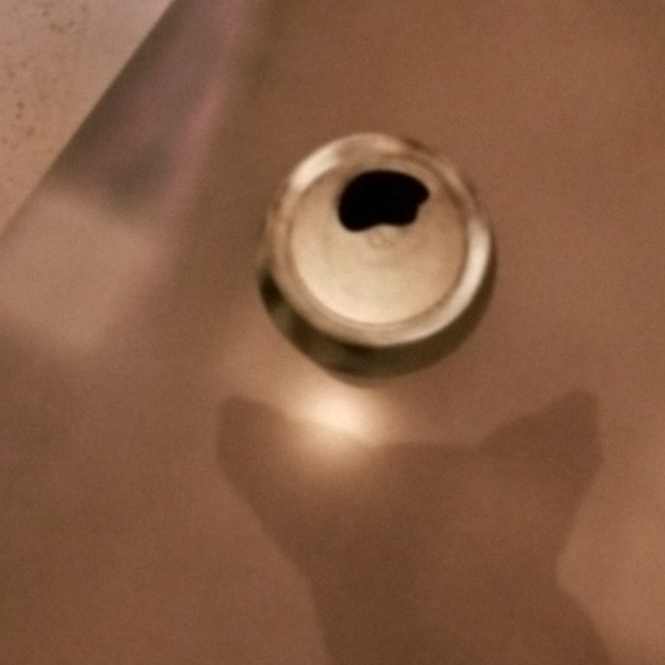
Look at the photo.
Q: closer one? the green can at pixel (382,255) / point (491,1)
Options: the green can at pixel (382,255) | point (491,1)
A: the green can at pixel (382,255)
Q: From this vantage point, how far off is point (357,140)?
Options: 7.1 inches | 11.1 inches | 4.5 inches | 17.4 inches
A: 4.5 inches
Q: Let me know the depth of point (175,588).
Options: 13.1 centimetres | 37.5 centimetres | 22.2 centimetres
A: 22.2 centimetres
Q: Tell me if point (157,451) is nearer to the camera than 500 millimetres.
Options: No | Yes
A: Yes
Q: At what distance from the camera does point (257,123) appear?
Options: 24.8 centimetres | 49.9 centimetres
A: 24.8 centimetres
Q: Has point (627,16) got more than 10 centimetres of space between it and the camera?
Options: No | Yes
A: Yes
